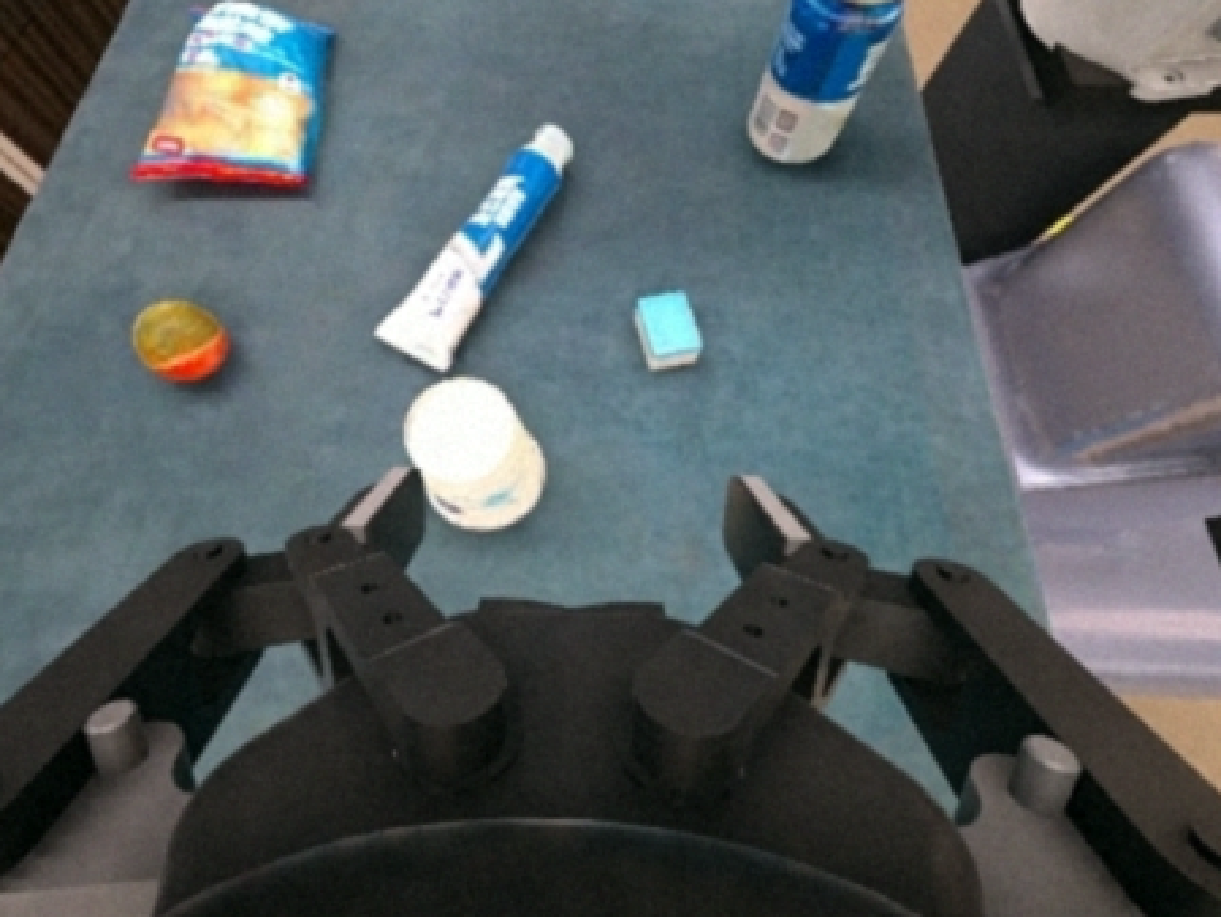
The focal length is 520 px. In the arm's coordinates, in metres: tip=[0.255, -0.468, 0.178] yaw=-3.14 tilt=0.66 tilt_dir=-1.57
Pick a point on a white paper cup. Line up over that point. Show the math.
White paper cup: pixel (478, 451)
Where the gripper would land: (571, 558)
Offset right in the image ~ -0.046 m
Offset up in the image ~ 0.040 m
Image right, in the arm's axes = (cos(yaw), sin(yaw)) = (cos(-3.14), sin(-3.14)) = (-1.000, -0.002)
Image up, in the arm's axes = (-sin(yaw), cos(yaw)) = (0.002, -1.000)
Move = offset right * image right + offset up * image up = -0.046 * (-1.000, -0.002) + 0.040 * (0.002, -1.000) = (0.046, -0.040) m
Goal = tip + move = (0.255, -0.468) + (0.046, -0.040) = (0.301, -0.508) m
Distance to move = sqrt(0.046**2 + (-0.040)**2) = 0.061 m
Lined up already (within 0.02 m)? 0.061 >= 0.02, so no
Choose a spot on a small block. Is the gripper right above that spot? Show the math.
Small block: pixel (676, 329)
Where the gripper would land: (571, 558)
Offset right in the image ~ 0.063 m
Offset up in the image ~ 0.142 m
Image right, in the arm's axes = (cos(yaw), sin(yaw)) = (cos(-3.14), sin(-3.14)) = (-1.000, -0.002)
Image up, in the arm's axes = (-sin(yaw), cos(yaw)) = (0.002, -1.000)
Move = offset right * image right + offset up * image up = 0.063 * (-1.000, -0.002) + 0.142 * (0.002, -1.000) = (-0.063, -0.142) m
Goal = tip + move = (0.255, -0.468) + (-0.063, -0.142) = (0.192, -0.610) m
Distance to move = sqrt((-0.063)**2 + (-0.142)**2) = 0.155 m
Lined up (within 0.02 m)? 0.155 >= 0.02, so no
